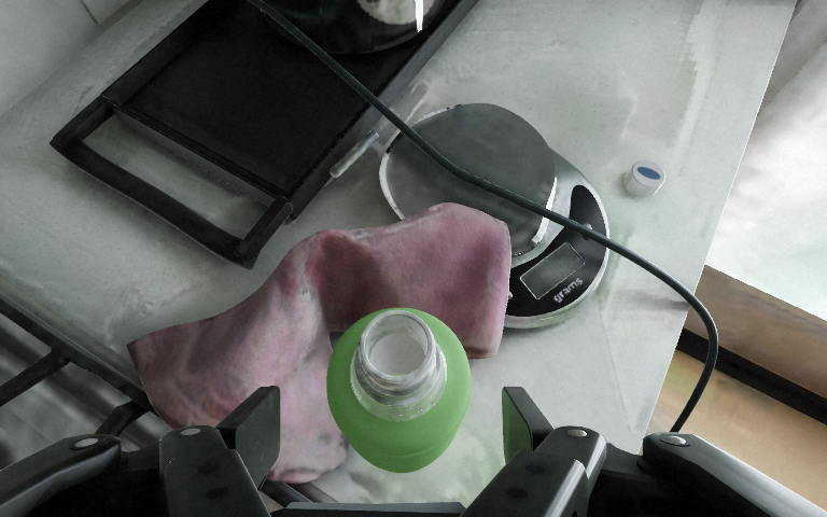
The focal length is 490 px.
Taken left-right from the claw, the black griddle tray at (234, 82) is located 165mm to the left.
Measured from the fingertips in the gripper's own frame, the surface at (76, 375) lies 240mm to the left, 46mm down and 201mm forward.
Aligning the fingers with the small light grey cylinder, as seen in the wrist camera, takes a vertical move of 102mm up.
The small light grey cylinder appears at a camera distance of 426mm.
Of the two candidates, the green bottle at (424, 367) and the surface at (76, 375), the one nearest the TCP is the green bottle at (424, 367).
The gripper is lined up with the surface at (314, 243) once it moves 56mm to the left and 51mm up.
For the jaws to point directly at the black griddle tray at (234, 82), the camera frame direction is up.
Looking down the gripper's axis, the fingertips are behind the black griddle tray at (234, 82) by 323mm.
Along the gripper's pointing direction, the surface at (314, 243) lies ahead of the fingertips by 154mm.
